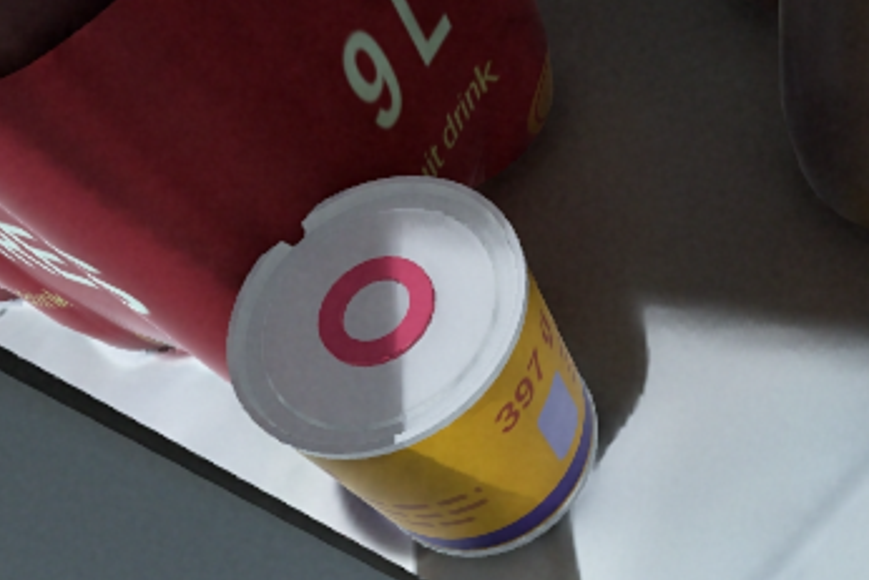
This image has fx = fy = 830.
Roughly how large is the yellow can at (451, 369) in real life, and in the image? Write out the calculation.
Physical size ≈ 10.9 cm
Endpoints: (277, 243), (589, 470)
Size in pixels = √((589 - 277)² + (470 - 243)²) = 386 px
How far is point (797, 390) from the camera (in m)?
0.251
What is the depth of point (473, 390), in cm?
17.8
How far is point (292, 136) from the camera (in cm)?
20.4
